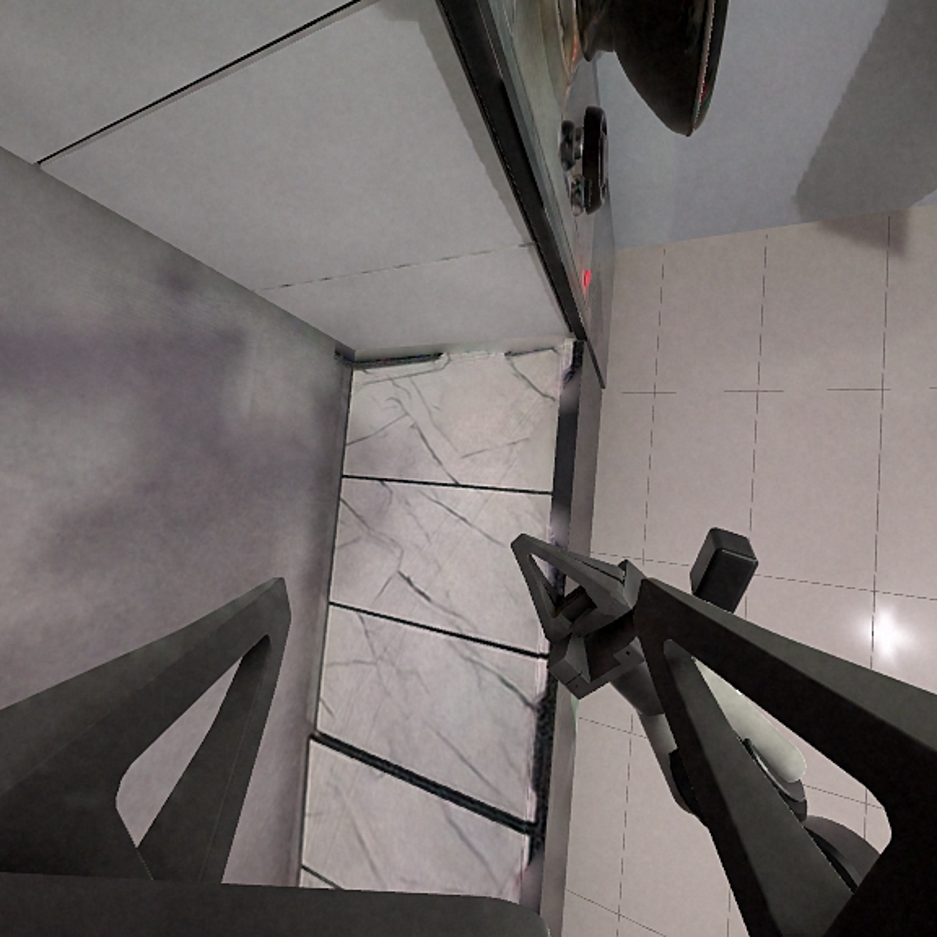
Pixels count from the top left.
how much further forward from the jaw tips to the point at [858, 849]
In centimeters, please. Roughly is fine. roughly 6 centimeters
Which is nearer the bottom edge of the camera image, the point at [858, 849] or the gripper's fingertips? the point at [858, 849]
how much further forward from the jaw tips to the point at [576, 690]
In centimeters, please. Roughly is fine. roughly 13 centimeters
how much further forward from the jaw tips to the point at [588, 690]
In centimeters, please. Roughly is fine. roughly 13 centimeters
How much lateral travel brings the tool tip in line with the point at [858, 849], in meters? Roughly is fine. right: 0.24 meters
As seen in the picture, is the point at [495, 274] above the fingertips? yes
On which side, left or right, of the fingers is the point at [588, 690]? right
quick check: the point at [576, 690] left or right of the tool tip right
